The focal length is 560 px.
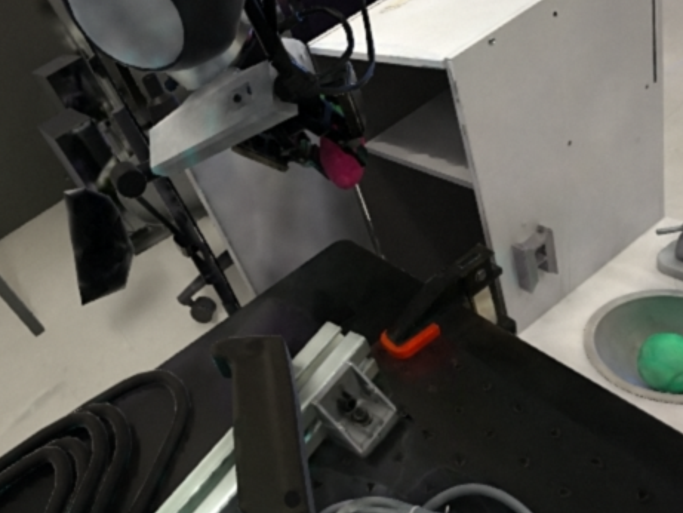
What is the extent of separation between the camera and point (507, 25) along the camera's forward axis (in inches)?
21.88

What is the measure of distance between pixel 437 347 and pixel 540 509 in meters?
0.131

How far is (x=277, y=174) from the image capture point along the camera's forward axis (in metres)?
0.694

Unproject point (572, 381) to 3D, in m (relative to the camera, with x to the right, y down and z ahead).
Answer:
(0.146, 0.081, 0.393)

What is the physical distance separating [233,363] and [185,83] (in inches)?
8.70

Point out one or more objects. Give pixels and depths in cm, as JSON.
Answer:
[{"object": "black handle", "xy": [260, 478], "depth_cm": 31.1}, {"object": "magenta plush radish", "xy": [332, 165], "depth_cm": 54.5}, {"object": "green lumpy ball", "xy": [674, 356], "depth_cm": 68.8}]

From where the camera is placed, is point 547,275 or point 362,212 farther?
point 362,212

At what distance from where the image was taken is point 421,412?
0.392 metres

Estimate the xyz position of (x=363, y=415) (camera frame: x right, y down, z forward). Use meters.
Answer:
(0.013, 0.106, 0.382)

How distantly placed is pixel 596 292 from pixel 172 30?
0.670 metres

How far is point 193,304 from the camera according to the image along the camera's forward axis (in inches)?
67.24

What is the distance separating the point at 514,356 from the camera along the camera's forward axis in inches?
16.56

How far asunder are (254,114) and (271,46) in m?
0.056

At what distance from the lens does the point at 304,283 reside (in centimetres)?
55.5

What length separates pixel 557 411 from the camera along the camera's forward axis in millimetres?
366

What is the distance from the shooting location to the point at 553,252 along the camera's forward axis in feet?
2.307

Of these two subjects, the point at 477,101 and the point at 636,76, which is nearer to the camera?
the point at 477,101

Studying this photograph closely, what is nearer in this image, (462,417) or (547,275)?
(462,417)
